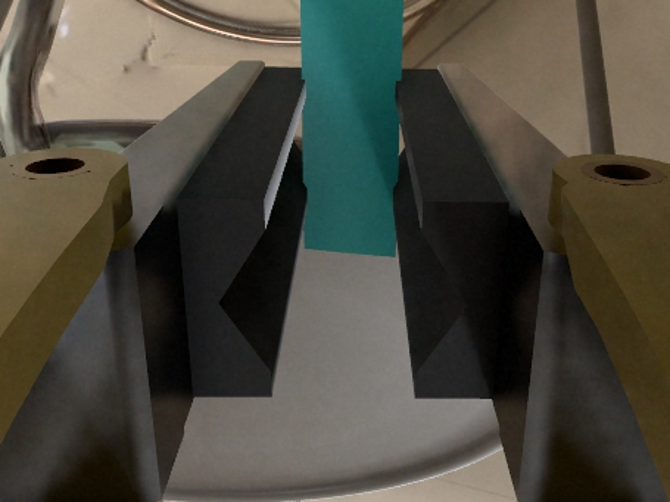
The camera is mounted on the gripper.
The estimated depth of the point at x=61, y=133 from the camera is 193 millimeters.
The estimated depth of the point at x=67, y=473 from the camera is 62 millimeters.
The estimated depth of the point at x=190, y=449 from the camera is 374 millimeters.
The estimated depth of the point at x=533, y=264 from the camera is 57 millimeters.
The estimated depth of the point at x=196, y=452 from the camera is 378 millimeters.
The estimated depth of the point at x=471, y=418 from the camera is 341 millimeters.
